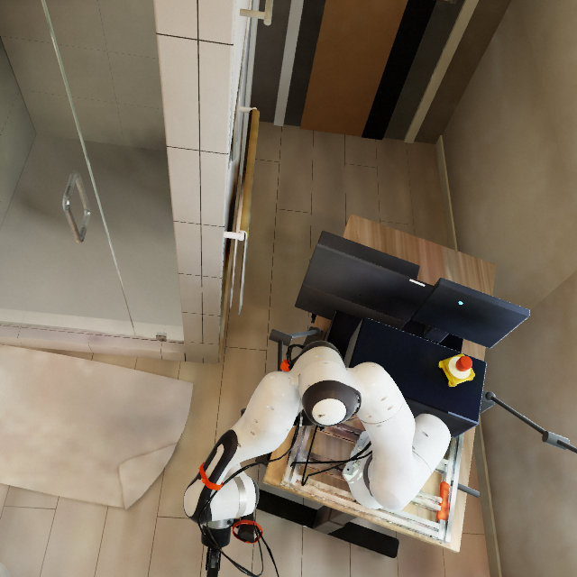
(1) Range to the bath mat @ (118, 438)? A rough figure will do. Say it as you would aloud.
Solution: two hundred twenty-seven centimetres
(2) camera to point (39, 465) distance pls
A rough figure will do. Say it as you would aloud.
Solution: two hundred eighteen centimetres
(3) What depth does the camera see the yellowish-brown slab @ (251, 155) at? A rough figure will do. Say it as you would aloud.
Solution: one hundred sixty-eight centimetres
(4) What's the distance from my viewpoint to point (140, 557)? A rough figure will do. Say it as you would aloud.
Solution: two hundred eight centimetres
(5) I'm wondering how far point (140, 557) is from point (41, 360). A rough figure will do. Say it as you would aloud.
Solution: ninety-five centimetres
